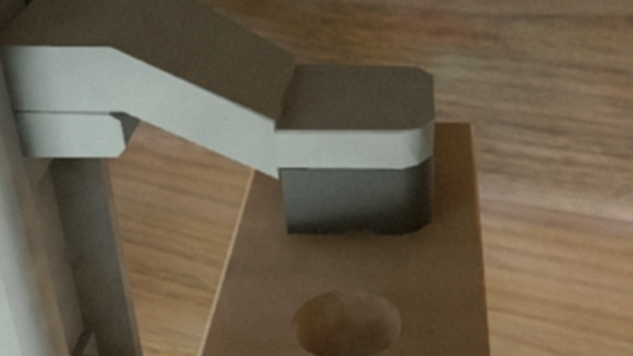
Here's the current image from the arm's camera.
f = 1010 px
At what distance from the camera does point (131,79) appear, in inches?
Close to 4.4 inches.
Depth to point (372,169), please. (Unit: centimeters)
Estimated at 11.7 centimeters.
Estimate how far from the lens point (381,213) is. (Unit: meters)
It's roughly 0.120 meters from the lens.
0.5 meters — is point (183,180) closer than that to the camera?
yes
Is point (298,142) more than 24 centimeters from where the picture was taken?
no
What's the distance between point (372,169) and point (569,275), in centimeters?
They're about 19.7 centimeters apart.
